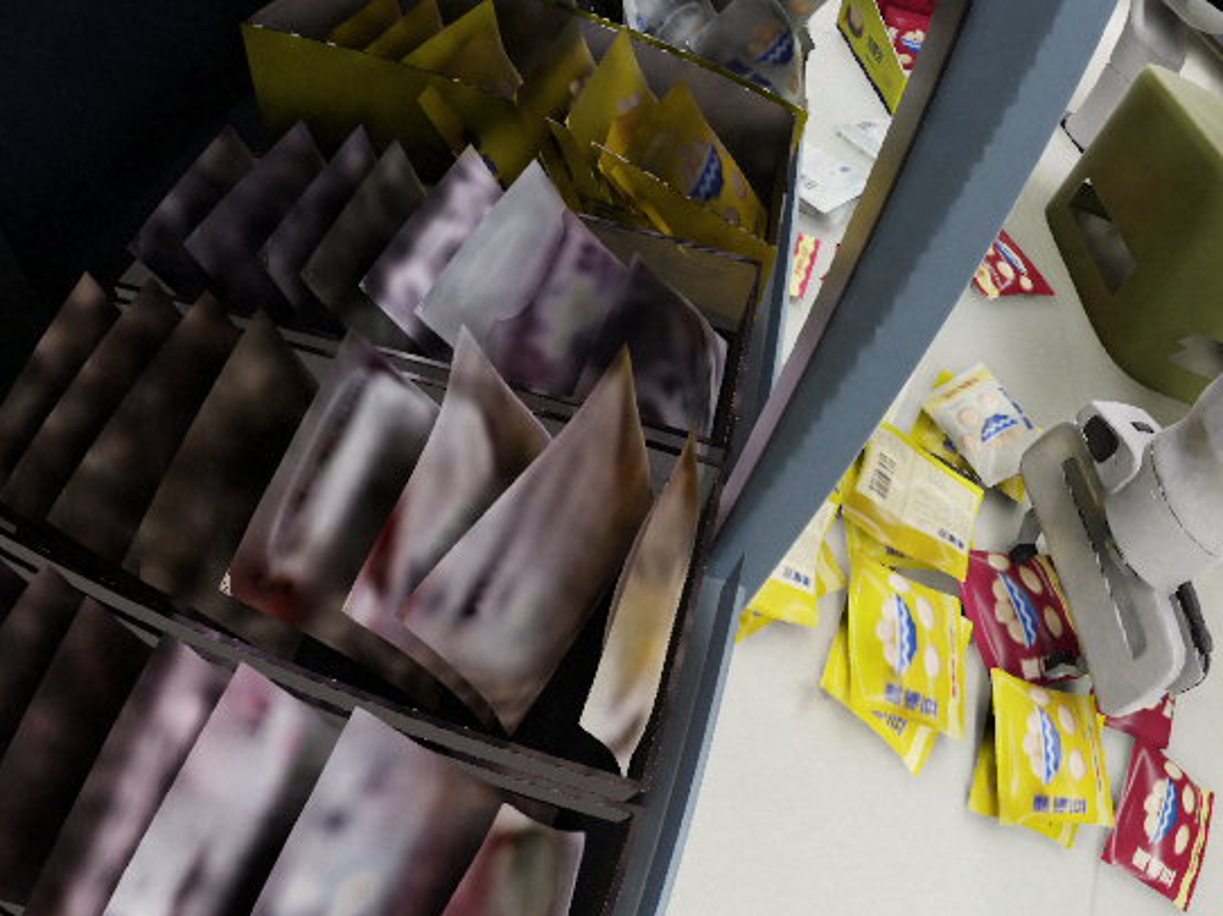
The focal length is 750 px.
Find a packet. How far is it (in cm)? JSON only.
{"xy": [515, 256], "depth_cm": 32.6}
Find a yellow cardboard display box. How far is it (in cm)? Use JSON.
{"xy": [872, 48], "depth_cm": 88.6}
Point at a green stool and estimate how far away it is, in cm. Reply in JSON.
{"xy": [1203, 260], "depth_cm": 50.5}
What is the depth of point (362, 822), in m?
0.184
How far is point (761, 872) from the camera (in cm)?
38.8
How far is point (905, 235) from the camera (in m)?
0.154
